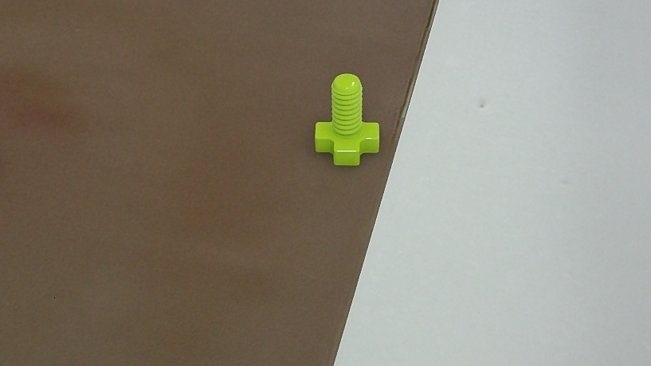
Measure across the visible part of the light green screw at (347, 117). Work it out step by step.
Actual size ≈ 6.3 cm
Opposite edges: (347, 74), (347, 165)
Size in the image = 165 − 74 = 91 px
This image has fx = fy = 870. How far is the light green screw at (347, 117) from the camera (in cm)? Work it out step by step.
Distance = focal length × actual size / size in the image = 870 × 6.3 / 91 = 60.2 cm
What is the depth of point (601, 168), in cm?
57.7
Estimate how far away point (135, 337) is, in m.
0.498
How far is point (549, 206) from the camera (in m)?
0.554
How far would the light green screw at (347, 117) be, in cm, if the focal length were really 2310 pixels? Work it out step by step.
Distance = focal length × actual size / size in the image = 2310 × 6.3 / 91 = 159.9 cm
